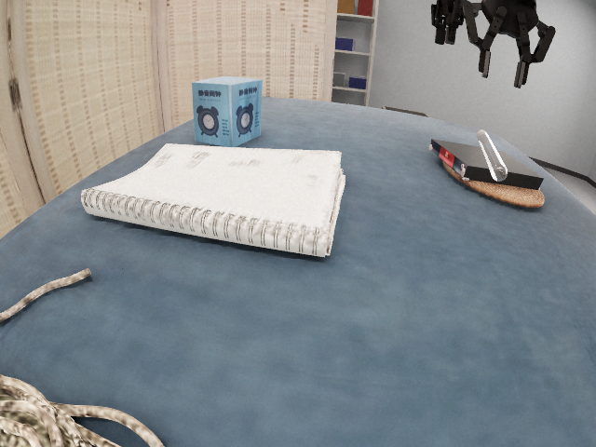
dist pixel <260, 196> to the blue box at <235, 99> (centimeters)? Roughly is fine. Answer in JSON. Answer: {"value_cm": 17}
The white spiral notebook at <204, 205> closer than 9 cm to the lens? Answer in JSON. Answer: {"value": false}
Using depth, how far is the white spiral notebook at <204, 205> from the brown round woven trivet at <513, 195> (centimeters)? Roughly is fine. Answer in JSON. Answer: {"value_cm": 34}
